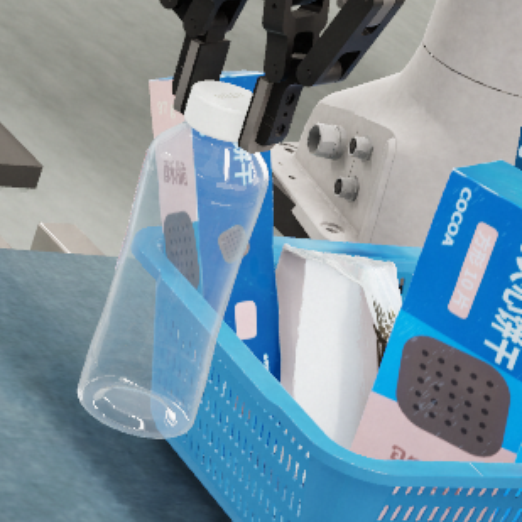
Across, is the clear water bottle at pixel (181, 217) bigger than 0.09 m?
no
